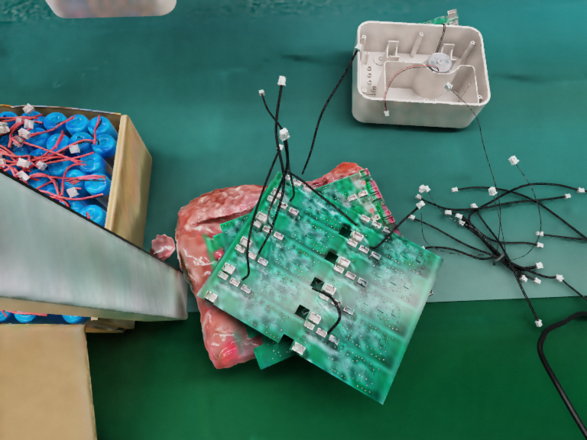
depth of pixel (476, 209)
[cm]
about 36.6 centimetres
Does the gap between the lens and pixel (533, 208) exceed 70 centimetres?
no
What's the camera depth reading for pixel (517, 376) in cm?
about 33.1 centimetres
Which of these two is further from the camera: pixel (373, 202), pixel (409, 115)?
pixel (409, 115)
